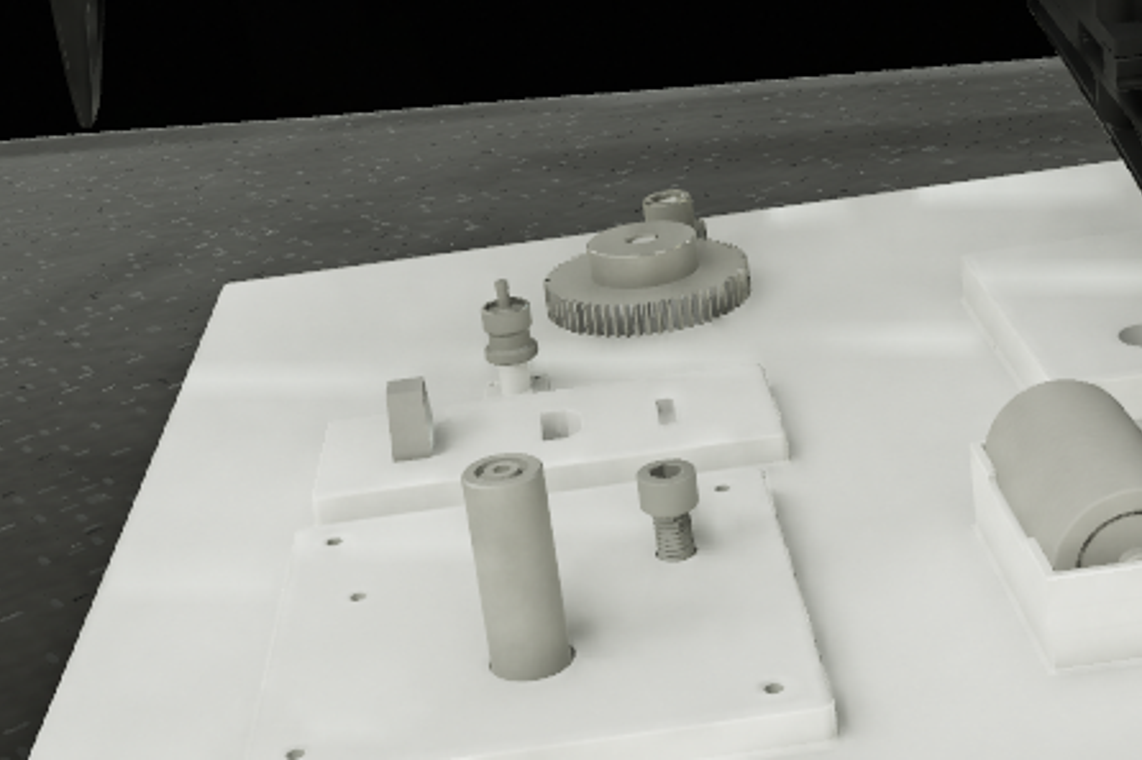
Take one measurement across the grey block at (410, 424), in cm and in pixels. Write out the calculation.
Actual size ≈ 2.1 cm
Opposite edges: (405, 378), (415, 459)
Apparent size = √((415 - 405)² + (459 - 378)²) = 82 px
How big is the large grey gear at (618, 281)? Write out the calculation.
Actual size ≈ 6.1 cm
Opposite edges: (545, 291), (747, 266)
Apparent size = √((747 - 545)² + (291 - 266)²) = 204 px
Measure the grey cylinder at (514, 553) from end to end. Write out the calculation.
Actual size ≈ 4.4 cm
Opposite edges: (499, 453), (533, 680)
Apparent size = √((533 - 499)² + (680 - 453)²) = 230 px
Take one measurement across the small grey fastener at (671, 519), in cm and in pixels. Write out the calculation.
Actual size ≈ 2.2 cm
Opposite edges: (664, 460), (677, 562)
Apparent size = √((677 - 664)² + (562 - 460)²) = 103 px
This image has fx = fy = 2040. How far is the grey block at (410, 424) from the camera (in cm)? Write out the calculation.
Distance = focal length × actual size / apparent size = 2040 × 2.1 / 82 = 52.2 cm
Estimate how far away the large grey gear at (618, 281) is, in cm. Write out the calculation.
Distance = focal length × actual size / apparent size = 2040 × 6.1 / 204 = 61.0 cm
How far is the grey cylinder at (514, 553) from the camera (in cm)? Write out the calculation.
Distance = focal length × actual size / apparent size = 2040 × 4.4 / 230 = 39.0 cm
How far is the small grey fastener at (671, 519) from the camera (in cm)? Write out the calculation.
Distance = focal length × actual size / apparent size = 2040 × 2.2 / 103 = 43.6 cm
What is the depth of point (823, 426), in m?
0.516
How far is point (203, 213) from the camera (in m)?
0.816
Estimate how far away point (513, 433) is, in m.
0.517
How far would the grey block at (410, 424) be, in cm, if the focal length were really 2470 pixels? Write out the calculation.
Distance = focal length × actual size / apparent size = 2470 × 2.1 / 82 = 63.3 cm
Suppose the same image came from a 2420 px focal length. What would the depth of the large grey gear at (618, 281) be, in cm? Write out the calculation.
Distance = focal length × actual size / apparent size = 2420 × 6.1 / 204 = 72.4 cm
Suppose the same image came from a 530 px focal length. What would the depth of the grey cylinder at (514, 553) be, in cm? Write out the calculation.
Distance = focal length × actual size / apparent size = 530 × 4.4 / 230 = 10.1 cm
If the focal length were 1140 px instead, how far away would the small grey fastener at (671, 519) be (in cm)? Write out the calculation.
Distance = focal length × actual size / apparent size = 1140 × 2.2 / 103 = 24.3 cm
